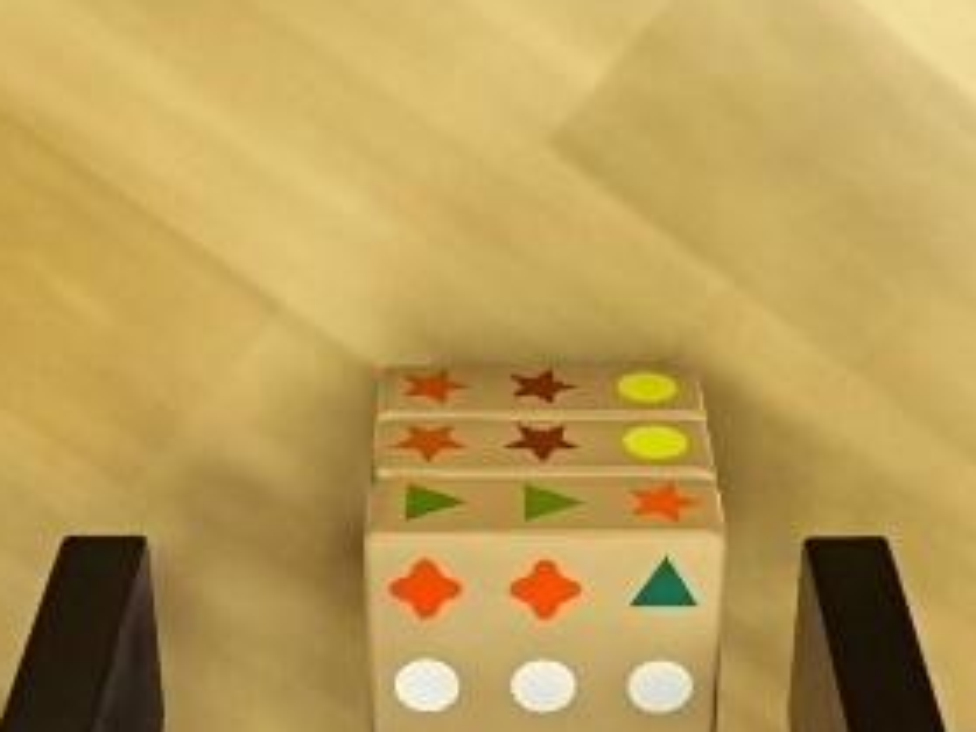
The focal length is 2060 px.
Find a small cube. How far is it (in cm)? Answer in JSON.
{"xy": [501, 562], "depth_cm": 16.9}
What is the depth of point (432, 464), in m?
0.178
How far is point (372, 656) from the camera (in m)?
0.173
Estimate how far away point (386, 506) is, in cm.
17.2
